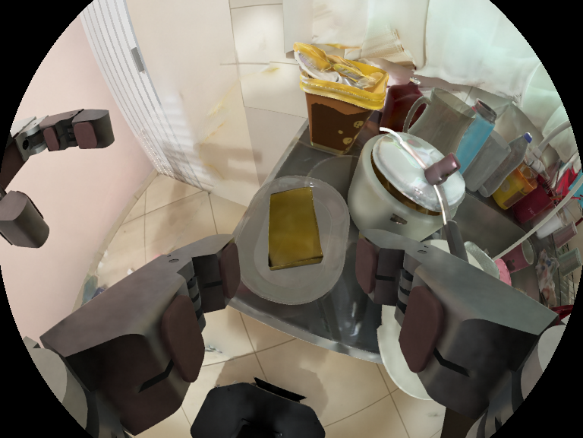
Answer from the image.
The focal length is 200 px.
distance from the brown yellow tub at (336, 121) to the yellow sponge at (296, 231) is roughly 21.7 centimetres
From the viewpoint of this photo, the yellow sponge at (296, 231) is 29.2 centimetres away.
Compared with the pot lid at (412, 159), the brown yellow tub at (336, 121) is farther from the lens by 10.6 centimetres.
